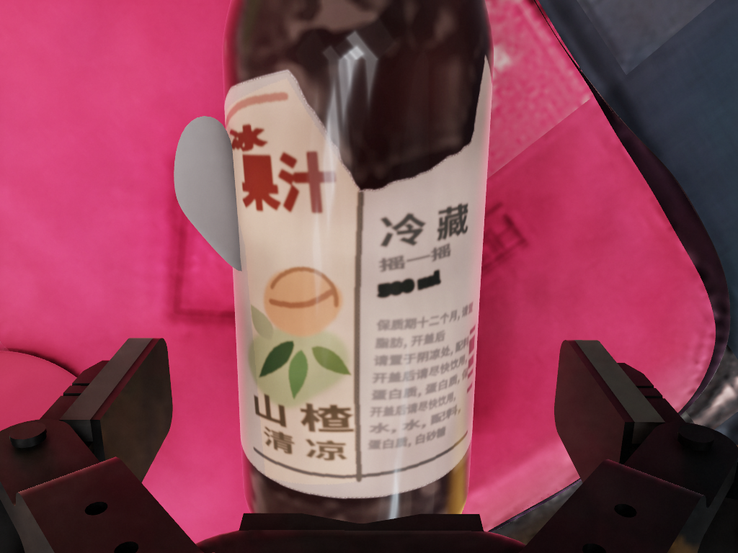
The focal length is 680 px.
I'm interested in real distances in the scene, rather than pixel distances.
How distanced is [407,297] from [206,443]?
123mm

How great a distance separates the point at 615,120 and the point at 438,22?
90 millimetres

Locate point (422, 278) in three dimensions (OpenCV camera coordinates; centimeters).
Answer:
(1.2, 0.0, 15.5)

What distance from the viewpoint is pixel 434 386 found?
16.6 centimetres

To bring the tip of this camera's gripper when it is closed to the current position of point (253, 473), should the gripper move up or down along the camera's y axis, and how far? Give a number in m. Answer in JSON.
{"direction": "down", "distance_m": 0.033}

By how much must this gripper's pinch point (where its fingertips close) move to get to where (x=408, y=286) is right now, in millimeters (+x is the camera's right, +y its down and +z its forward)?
(10, -18, 1)

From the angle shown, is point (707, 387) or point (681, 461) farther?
point (707, 387)

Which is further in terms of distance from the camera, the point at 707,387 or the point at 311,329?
the point at 707,387

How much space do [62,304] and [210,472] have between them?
0.08m

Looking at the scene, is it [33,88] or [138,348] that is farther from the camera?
[33,88]

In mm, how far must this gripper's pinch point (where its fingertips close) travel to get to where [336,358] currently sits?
8

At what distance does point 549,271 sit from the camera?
0.728 ft

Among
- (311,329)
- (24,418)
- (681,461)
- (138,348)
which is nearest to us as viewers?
(681,461)

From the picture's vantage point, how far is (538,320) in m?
0.23

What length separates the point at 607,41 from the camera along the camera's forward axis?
20.3 centimetres

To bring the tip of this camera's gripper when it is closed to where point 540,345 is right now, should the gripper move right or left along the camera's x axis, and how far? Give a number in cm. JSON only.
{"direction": "right", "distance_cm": 6.0}

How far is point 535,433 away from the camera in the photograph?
0.791 ft

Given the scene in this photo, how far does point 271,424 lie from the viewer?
0.17 metres

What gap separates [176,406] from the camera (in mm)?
237

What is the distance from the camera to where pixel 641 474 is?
3.38 inches

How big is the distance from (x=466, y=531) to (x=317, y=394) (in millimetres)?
81

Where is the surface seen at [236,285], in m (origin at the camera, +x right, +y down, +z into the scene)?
(-0.034, 0.002, 0.173)

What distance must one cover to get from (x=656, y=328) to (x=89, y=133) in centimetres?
19.5

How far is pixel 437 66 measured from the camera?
5.59 inches

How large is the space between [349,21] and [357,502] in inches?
4.44

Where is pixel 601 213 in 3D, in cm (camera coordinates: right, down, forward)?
(7.4, -2.0, 21.6)

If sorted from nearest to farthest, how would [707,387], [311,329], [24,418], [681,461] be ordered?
1. [681,461]
2. [311,329]
3. [24,418]
4. [707,387]
